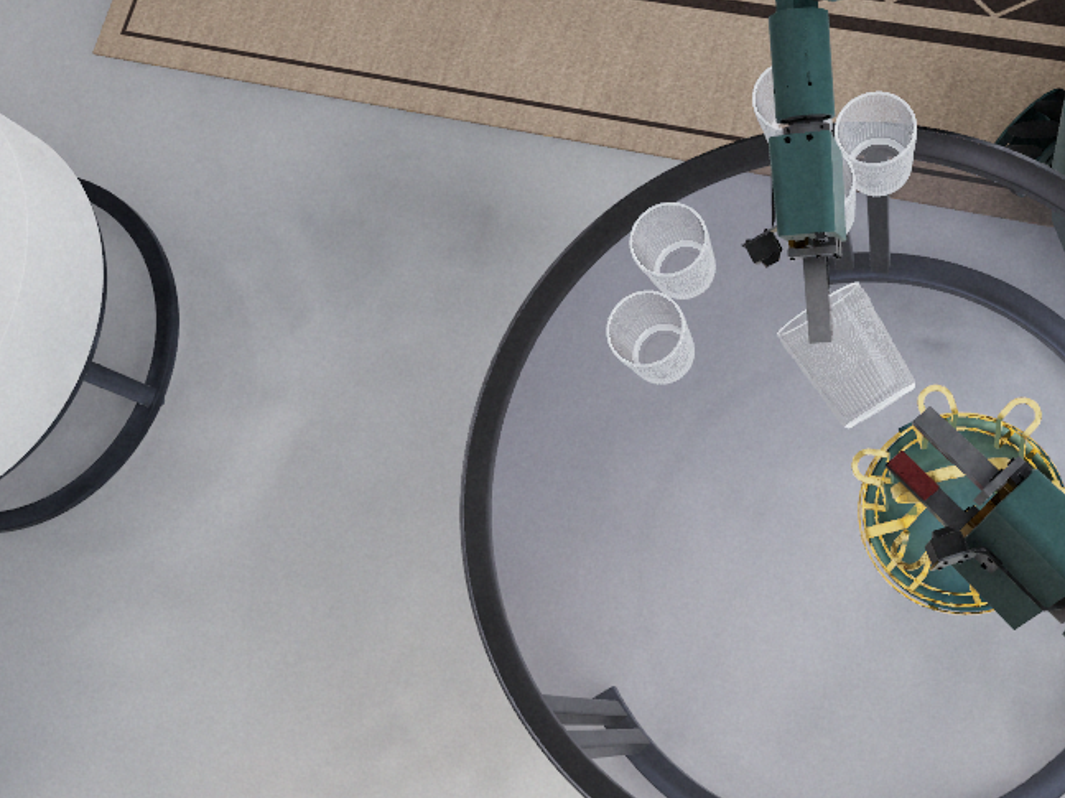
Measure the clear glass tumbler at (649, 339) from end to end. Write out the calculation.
True size ≈ 8.1 cm
Opposite edges: (624, 365), (680, 309)
Apparent size = √((680 - 624)² + (365 - 309)²) = 79 px
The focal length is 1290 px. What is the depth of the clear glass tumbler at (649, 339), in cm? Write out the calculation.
Depth = focal length · true size / apparent size = 1290 · 8.1 / 79 = 132.3 cm
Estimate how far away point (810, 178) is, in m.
0.944
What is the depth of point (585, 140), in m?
1.932
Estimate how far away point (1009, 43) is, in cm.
181.6
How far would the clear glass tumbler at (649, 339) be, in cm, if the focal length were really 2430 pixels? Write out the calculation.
Depth = focal length · true size / apparent size = 2430 · 8.1 / 79 = 249.2 cm
